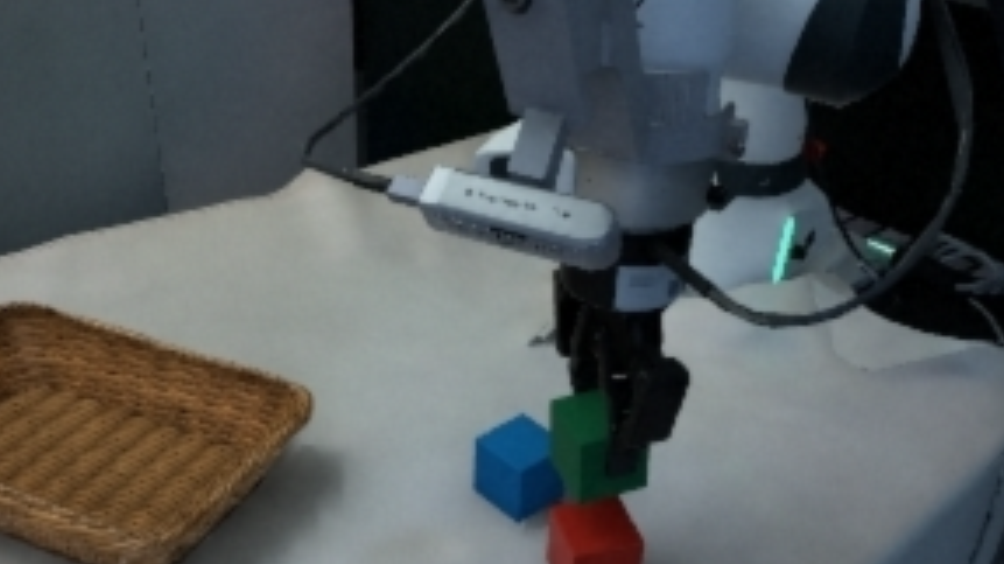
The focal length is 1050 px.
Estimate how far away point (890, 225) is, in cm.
128.0
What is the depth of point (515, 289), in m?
1.035
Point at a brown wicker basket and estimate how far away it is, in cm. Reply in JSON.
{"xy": [57, 425], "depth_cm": 80.8}
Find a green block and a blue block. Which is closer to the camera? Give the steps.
Green block: at (585, 415), depth: about 66.3 cm
Blue block: at (522, 450), depth: about 75.6 cm
Comparison: 66.3 < 75.6
Answer: green block
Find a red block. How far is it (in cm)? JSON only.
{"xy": [606, 551], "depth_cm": 67.5}
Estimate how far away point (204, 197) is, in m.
1.845
